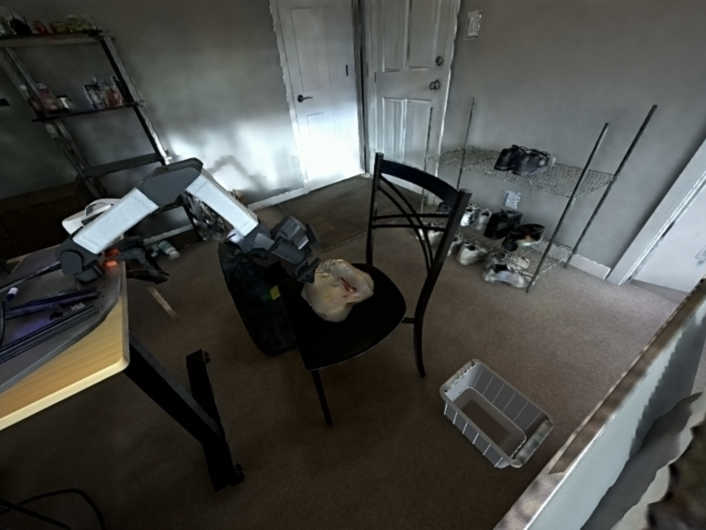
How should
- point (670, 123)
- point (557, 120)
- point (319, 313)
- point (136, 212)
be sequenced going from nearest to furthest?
point (136, 212)
point (319, 313)
point (670, 123)
point (557, 120)

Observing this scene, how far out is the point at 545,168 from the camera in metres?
1.52

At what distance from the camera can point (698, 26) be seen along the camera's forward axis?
1128mm

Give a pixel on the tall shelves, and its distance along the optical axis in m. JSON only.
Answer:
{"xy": [108, 40], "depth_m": 1.469}

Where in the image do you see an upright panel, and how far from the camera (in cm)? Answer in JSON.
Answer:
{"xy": [625, 423], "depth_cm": 41.9}

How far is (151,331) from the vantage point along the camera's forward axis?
155.1 cm

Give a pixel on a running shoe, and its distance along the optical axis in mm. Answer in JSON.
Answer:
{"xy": [497, 271], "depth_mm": 1676}

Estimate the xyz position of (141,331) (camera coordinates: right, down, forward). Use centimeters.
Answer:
(-133.4, 41.3, 155.5)

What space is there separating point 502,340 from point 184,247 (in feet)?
8.15

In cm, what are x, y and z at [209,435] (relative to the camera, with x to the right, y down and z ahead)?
(-53.2, 61.9, 92.8)

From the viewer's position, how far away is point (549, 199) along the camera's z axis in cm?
179.8

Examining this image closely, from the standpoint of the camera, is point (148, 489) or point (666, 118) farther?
point (666, 118)

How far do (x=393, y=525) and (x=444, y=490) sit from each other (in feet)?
0.68

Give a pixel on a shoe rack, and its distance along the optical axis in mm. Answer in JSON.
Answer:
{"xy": [572, 197], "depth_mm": 1262}

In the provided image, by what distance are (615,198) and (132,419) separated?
2.69 meters

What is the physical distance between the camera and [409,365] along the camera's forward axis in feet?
4.29

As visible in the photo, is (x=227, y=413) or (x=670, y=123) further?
(x=670, y=123)

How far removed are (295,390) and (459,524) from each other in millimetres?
753

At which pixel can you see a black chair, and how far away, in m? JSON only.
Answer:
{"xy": [367, 332], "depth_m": 0.901}

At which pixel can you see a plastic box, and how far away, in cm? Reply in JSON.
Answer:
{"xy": [500, 420], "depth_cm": 110.6}

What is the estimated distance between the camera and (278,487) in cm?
94.9

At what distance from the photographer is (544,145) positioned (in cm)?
171.0

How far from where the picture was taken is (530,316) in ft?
4.95
